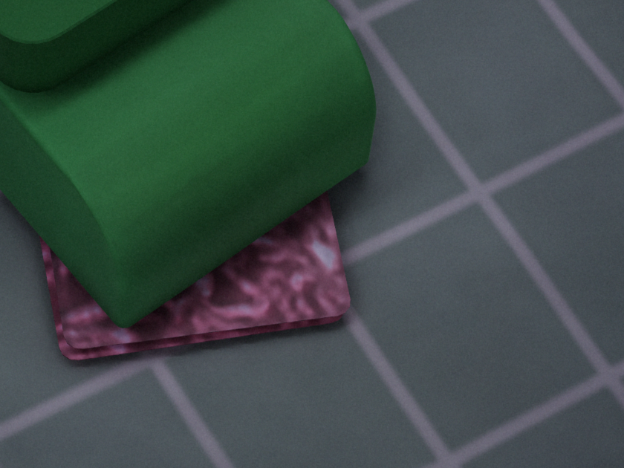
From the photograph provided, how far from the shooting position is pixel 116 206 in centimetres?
49.3

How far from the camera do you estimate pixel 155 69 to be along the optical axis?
50.3cm

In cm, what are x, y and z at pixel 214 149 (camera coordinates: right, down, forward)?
(-1.8, -1.6, 50.1)

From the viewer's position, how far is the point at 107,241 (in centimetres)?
49.4

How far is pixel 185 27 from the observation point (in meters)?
0.51

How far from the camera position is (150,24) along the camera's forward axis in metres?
0.51

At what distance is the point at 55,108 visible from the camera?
1.632 ft

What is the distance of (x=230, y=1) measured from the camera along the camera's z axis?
1.680 feet

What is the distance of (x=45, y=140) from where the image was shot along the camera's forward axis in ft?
1.62

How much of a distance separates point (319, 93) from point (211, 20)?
0.082 feet

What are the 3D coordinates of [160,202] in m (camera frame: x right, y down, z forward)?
(-0.028, -0.006, 0.497)

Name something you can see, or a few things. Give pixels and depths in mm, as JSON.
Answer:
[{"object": "pink patterned rectangle", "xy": [239, 287], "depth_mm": 524}]

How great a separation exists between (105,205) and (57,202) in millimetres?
16

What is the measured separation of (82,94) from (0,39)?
0.070ft

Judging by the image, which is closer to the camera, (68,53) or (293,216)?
(68,53)

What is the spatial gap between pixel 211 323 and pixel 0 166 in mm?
51

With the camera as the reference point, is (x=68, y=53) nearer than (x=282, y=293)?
Yes
